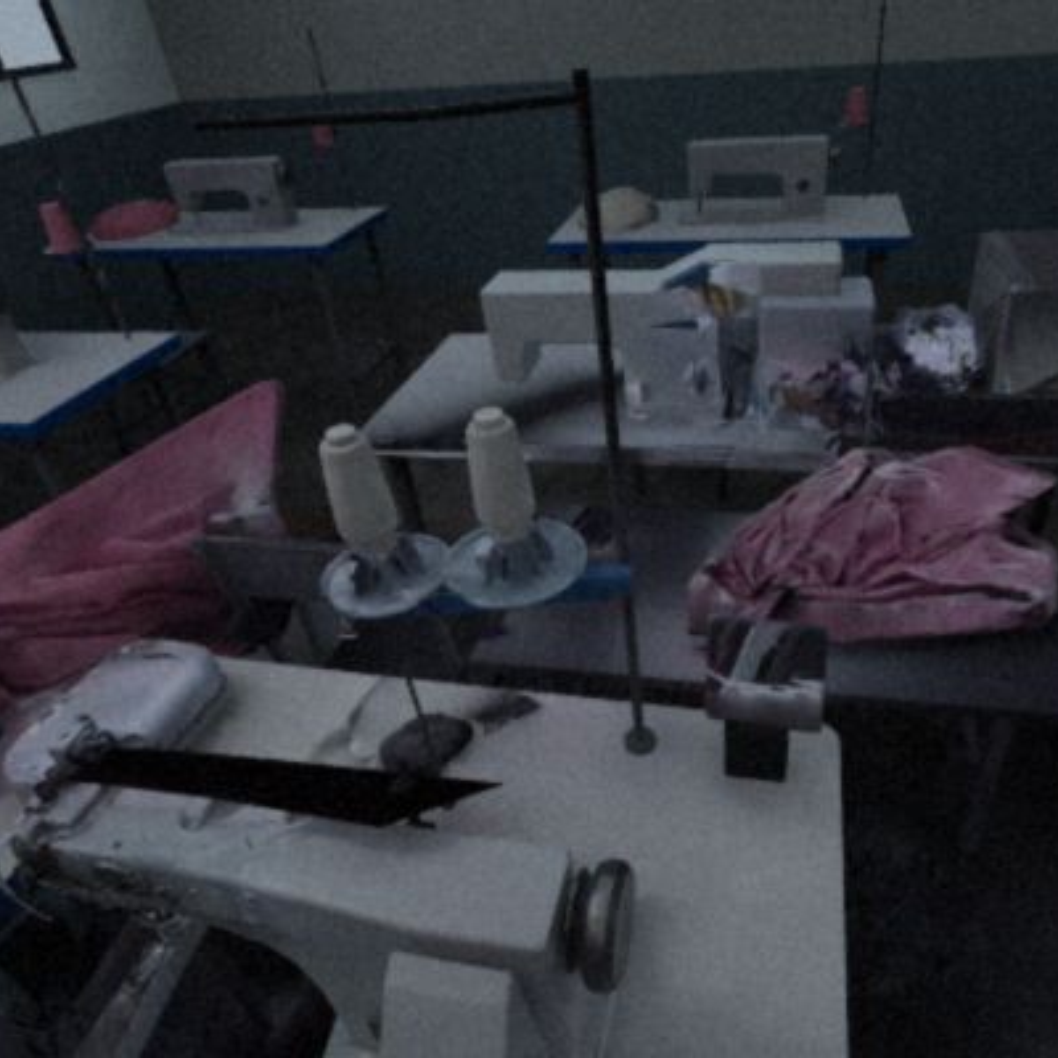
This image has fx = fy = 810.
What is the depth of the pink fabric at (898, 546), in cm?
130.1
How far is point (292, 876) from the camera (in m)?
0.577
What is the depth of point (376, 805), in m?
0.589
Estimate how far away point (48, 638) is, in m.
1.099
